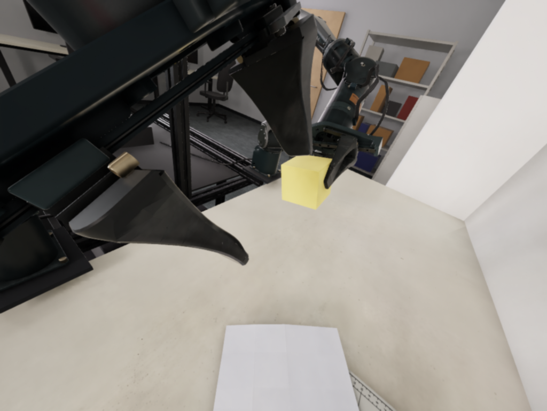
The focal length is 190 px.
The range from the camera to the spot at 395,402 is 270 millimeters.
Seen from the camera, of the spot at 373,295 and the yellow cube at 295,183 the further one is the spot at 373,295.
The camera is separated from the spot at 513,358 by 362 millimeters.
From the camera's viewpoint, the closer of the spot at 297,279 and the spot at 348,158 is the spot at 348,158.
